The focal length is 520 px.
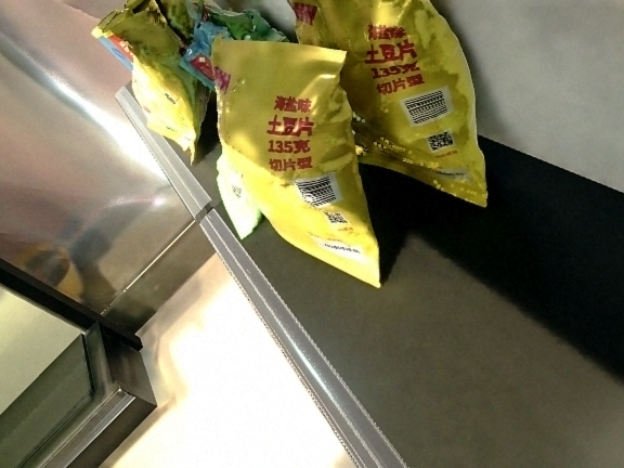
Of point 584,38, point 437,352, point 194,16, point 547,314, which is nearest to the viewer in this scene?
point 584,38

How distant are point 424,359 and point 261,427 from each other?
0.99m

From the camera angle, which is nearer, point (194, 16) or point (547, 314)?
point (547, 314)

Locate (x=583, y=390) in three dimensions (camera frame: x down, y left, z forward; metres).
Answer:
(0.105, -0.182, 0.343)

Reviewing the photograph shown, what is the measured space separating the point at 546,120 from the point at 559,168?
0.06m

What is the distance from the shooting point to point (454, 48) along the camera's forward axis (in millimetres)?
412

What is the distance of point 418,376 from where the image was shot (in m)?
0.42

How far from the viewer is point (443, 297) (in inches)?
17.65

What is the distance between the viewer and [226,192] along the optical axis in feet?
2.34

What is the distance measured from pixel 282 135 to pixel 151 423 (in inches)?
53.89

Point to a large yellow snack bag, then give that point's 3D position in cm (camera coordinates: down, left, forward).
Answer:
(312,157), at (-6.5, -0.1, 43.8)

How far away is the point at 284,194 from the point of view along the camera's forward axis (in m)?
0.48

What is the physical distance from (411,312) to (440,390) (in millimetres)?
79

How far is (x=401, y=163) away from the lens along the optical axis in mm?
532

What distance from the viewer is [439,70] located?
1.362ft

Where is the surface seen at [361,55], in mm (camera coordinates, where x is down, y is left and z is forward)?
(-149, -41, 430)

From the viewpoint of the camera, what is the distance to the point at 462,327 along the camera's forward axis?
421 millimetres

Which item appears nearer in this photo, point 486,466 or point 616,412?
point 616,412
